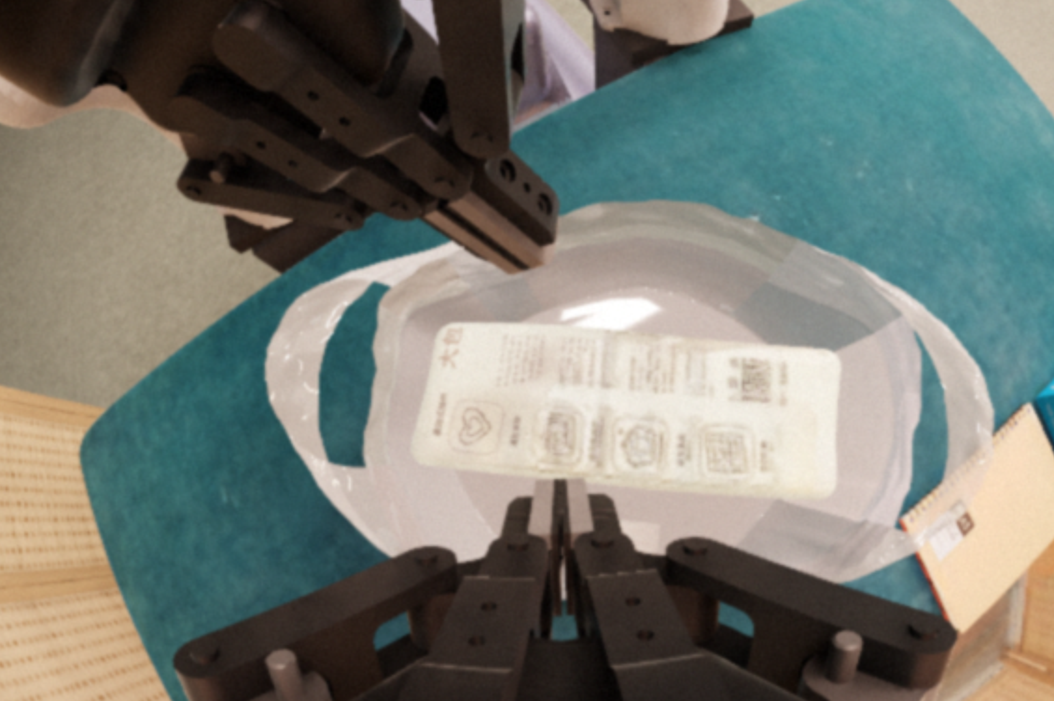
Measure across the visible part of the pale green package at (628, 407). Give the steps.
True span ≈ 9.8 cm
Endpoints: (621, 486), (636, 332)
Span in pixels = √((636 - 621)² + (486 - 332)²) = 155 px
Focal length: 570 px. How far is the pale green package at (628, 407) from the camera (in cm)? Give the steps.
Depth = focal length · true span / span in pixels = 570 · 9.8 / 155 = 36.0 cm
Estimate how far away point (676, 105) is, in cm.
57.6
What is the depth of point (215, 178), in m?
0.127
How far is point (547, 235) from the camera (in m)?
0.152
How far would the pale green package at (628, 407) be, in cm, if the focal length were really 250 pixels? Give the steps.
Depth = focal length · true span / span in pixels = 250 · 9.8 / 155 = 15.8 cm
